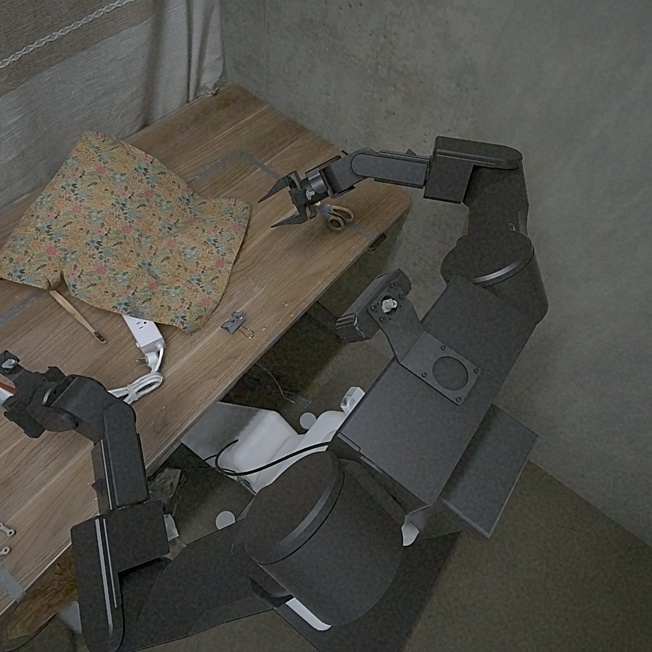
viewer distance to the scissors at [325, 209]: 1.23 meters
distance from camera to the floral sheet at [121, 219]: 1.05 meters
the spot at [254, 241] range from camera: 1.16 meters
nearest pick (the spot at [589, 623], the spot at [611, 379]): the spot at [611, 379]
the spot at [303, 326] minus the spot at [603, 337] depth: 0.80 meters
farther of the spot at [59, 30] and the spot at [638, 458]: the spot at [638, 458]
